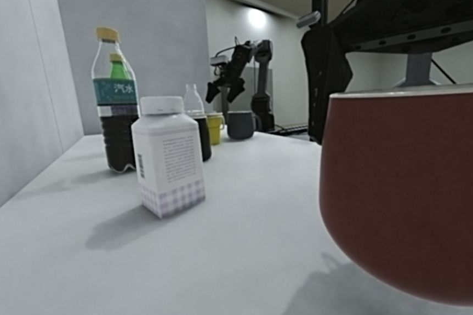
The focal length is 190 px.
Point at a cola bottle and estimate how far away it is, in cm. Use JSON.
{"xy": [119, 147], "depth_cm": 33.3}
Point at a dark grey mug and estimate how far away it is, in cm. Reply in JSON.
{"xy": [245, 128], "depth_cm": 60.4}
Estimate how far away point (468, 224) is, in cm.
6.2
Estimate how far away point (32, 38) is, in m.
0.426
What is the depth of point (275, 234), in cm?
17.2
